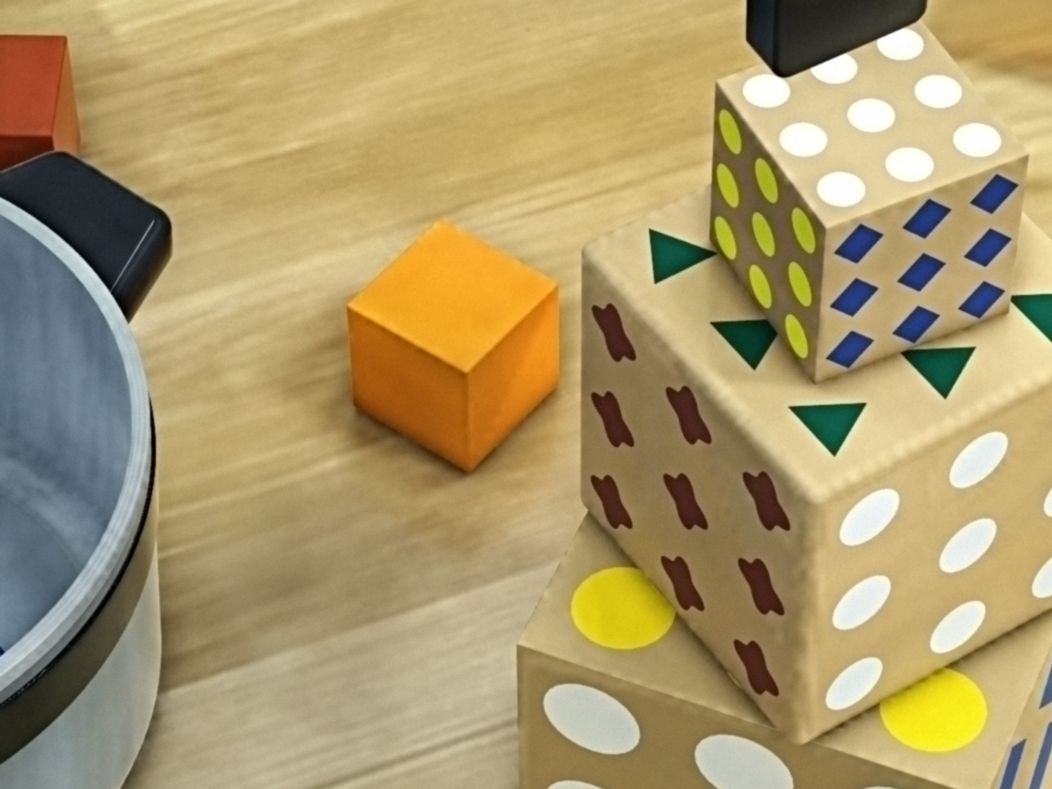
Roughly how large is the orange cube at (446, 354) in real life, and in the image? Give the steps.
Physical size ≈ 3.5 cm
Edges: (401, 433), (505, 253)
Size in the image = √((505 - 401)² + (433 - 253)²) = 208 px
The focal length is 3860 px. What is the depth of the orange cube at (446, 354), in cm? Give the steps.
Distance from the camera = focal length × physical size / size in the image = 3860 × 3.5 / 208 = 65.0 cm
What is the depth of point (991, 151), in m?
0.484
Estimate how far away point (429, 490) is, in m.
0.647
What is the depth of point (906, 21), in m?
0.461
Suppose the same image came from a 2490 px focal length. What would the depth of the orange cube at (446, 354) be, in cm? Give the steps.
Distance from the camera = focal length × physical size / size in the image = 2490 × 3.5 / 208 = 41.9 cm
